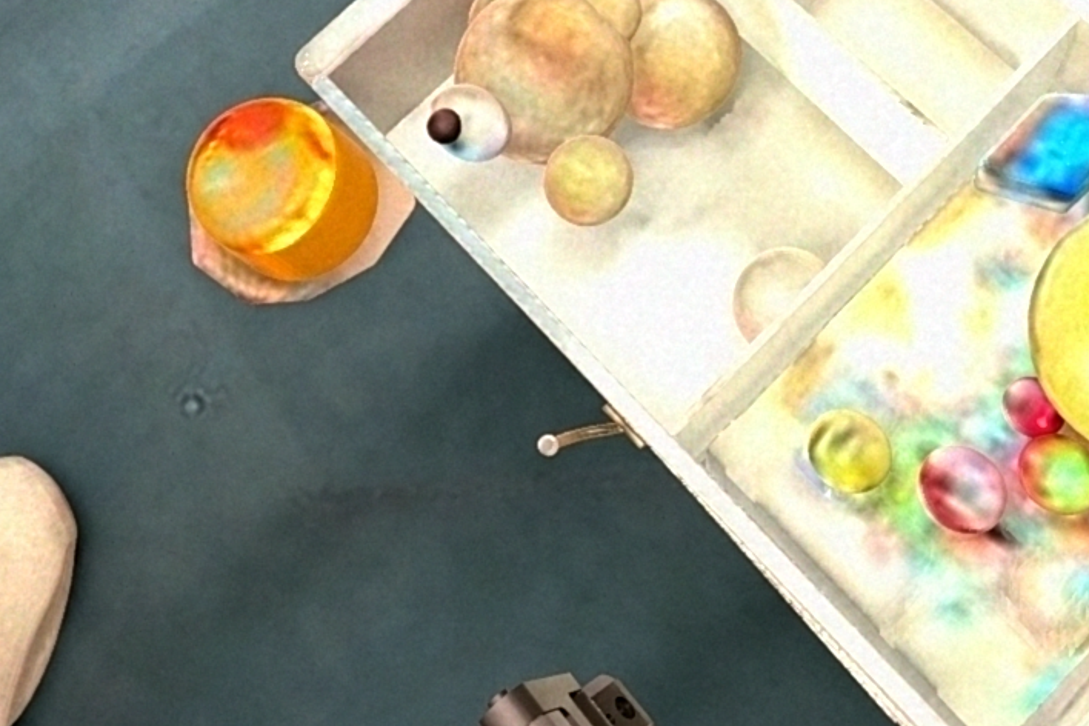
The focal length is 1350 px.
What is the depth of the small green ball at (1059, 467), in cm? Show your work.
True size ≈ 1.5 cm
Opposite edges: (1059, 434), (1059, 514)
Size in the image = 514 − 434 = 80 px
Distance from the camera = focal length × true size ÷ size in the image = 1350 × 1.5 ÷ 80 = 25.3 cm
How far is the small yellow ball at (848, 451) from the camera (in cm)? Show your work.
True size ≈ 1.6 cm
Opposite edges: (807, 451), (892, 451)
Size in the image = 892 − 807 = 85 px
Distance from the camera = focal length × true size ÷ size in the image = 1350 × 1.6 ÷ 85 = 25.4 cm
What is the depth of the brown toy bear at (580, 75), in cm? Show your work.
True size ≈ 5.5 cm
Opposite edges: (469, 12), (674, 129)
Size in the image = √((674 − 469)² + (129 − 12)²) = 236 px
Distance from the camera = focal length × true size ÷ size in the image = 1350 × 5.5 ÷ 236 = 31.5 cm
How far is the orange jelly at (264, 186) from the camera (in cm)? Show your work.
True size ≈ 8.3 cm
Opposite edges: (208, 127), (350, 277)
Size in the image = √((350 − 208)² + (277 − 127)²) = 207 px
Distance from the camera = focal length × true size ÷ size in the image = 1350 × 8.3 ÷ 207 = 54.1 cm
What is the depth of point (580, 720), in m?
0.287
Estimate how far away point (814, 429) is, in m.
0.272
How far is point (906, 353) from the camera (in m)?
0.279
